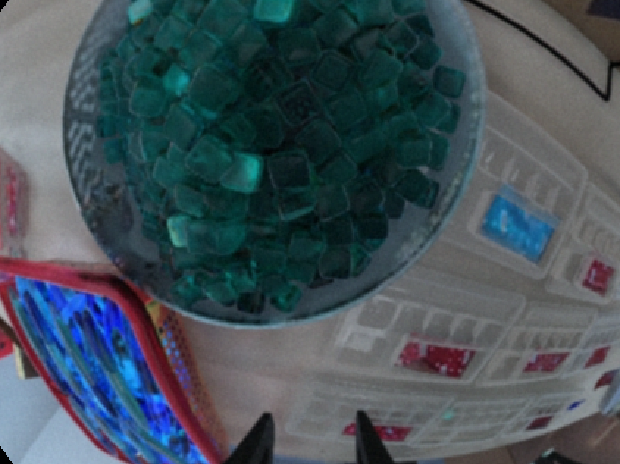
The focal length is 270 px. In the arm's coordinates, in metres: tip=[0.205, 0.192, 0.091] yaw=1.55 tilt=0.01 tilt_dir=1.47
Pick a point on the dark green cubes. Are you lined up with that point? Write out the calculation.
Dark green cubes: pixel (172, 58)
Going straight down, the gripper lands at: (319, 299)
Error right in the image: about -0.057 m
Error up in the image: about 0.148 m
Image right, in the arm's axes = (cos(yaw), sin(yaw)) = (cos(1.55), sin(1.55)) = (0.021, 1.000)
Image up, in the arm's axes = (-sin(yaw), cos(yaw)) = (-1.000, 0.021)
Move = error right * image right + error up * image up = -0.057 * (0.021, 1.000) + 0.148 * (-1.000, 0.021) = (-0.149, -0.054) m
Goal = tip + move = (0.205, 0.192) + (-0.149, -0.054) = (0.056, 0.138) m
Distance to move = sqrt((-0.149)^2 + (-0.054)^2) = 0.158 m
Lined up (within 0.02 m)? 0.158 >= 0.02, so no
